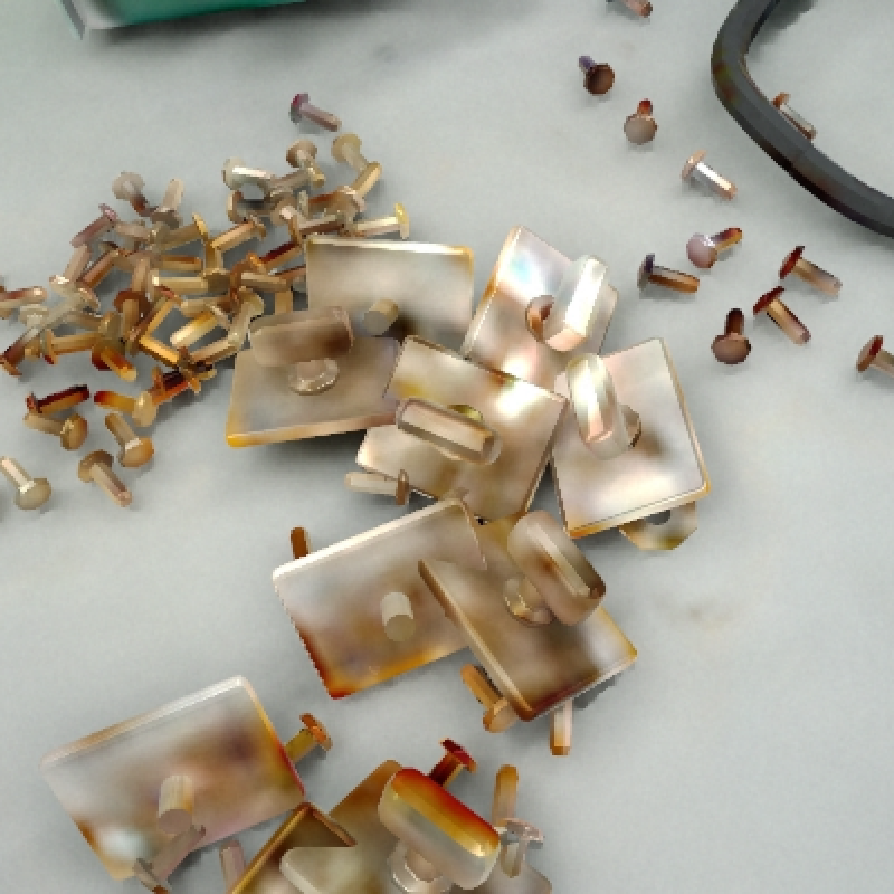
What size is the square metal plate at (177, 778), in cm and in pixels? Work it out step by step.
Real size ≈ 2.5 cm
Opposite edges: (74, 820), (277, 736)
Apparent size = √((277 - 74)² + (820 - 736)²) = 220 px
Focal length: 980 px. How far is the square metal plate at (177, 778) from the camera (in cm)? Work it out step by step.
Distance from the camera = focal length × real size / apparent size = 980 × 2.5 / 220 = 11.1 cm
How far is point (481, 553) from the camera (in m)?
0.123
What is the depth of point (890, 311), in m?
0.147
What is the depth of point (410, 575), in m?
0.122
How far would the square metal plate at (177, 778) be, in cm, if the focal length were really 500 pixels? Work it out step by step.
Distance from the camera = focal length × real size / apparent size = 500 × 2.5 / 220 = 5.7 cm
